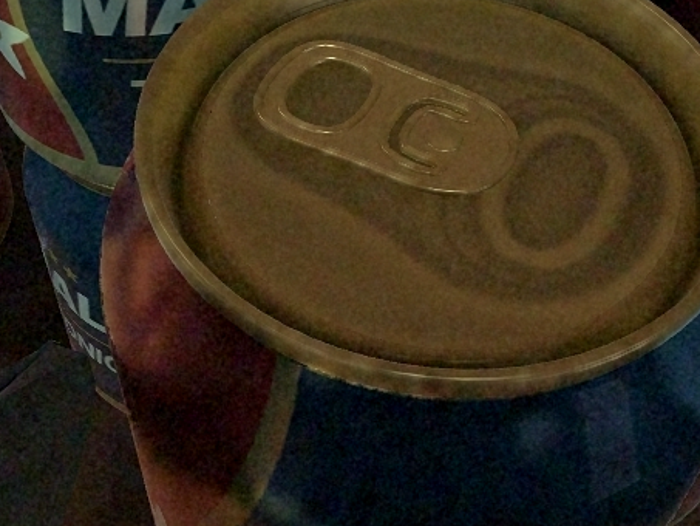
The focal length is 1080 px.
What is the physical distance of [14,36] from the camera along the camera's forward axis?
171mm

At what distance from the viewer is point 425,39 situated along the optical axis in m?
0.106

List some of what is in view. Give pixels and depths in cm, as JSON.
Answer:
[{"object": "red blue can", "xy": [385, 194], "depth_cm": 9.3}]

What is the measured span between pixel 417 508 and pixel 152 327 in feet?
0.088

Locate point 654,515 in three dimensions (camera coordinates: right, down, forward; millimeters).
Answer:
(27, 22, 97)

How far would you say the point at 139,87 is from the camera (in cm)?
17.3

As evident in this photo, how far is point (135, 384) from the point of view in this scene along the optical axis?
9.5cm

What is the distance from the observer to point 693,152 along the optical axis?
101 millimetres

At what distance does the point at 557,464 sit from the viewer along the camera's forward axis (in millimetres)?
85

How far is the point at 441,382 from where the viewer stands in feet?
0.255

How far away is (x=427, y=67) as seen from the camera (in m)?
0.103

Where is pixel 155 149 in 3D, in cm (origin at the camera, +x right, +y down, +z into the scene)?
(-1.7, -1.0, 9.3)
